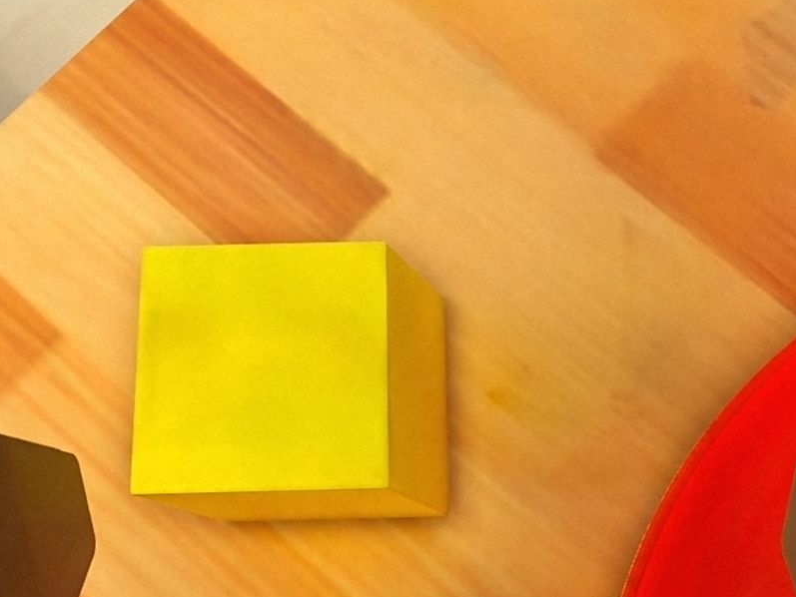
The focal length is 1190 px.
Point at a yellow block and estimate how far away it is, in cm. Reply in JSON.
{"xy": [359, 378], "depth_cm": 18.2}
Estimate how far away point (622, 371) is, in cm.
21.1
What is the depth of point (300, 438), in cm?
18.0
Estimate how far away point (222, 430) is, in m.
0.180
